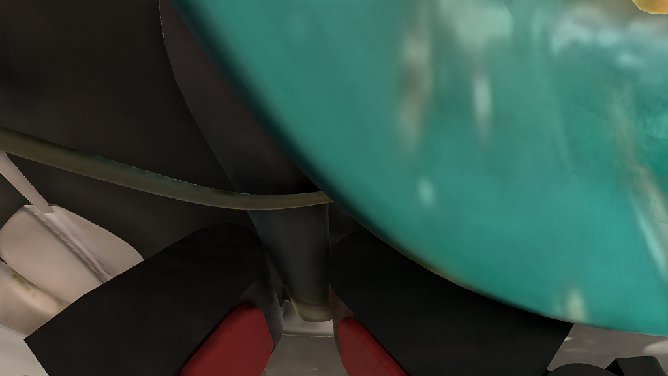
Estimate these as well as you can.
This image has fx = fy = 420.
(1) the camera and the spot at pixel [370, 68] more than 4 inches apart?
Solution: no
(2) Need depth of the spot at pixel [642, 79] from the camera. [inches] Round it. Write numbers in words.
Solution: three inches
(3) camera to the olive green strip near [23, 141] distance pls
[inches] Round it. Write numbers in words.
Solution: three inches
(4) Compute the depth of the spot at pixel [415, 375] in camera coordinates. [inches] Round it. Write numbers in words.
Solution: three inches
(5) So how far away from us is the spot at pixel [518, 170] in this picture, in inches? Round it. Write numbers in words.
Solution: three inches
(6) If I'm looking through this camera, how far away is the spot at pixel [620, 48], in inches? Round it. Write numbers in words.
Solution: three inches
